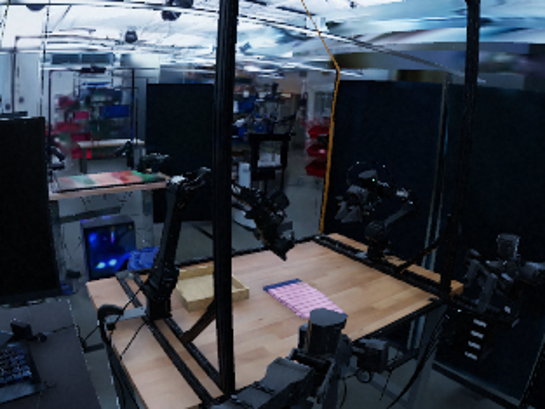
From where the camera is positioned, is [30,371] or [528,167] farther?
[528,167]

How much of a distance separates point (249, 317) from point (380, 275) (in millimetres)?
597

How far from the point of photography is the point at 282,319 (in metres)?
1.17

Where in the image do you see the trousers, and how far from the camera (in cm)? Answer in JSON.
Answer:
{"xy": [296, 291], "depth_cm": 133.4}

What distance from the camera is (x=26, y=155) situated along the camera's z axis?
653mm

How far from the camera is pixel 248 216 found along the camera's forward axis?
4.019 ft

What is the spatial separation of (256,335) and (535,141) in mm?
1544

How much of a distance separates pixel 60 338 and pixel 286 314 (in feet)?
2.21

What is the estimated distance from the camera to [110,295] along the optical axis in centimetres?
125.1

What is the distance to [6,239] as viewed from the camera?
26.18 inches

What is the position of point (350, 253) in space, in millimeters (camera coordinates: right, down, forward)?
(338, 211, 1686)

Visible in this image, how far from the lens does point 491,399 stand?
190.3cm

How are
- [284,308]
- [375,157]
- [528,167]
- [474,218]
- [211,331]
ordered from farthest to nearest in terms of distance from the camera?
[375,157], [474,218], [528,167], [284,308], [211,331]

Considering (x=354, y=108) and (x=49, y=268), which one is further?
(x=354, y=108)

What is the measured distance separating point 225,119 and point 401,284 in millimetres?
1050

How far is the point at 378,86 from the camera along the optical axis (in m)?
2.30

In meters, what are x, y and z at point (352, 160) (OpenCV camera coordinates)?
(0.522, -0.286, 2.549)

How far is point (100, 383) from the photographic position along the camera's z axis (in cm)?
202.4
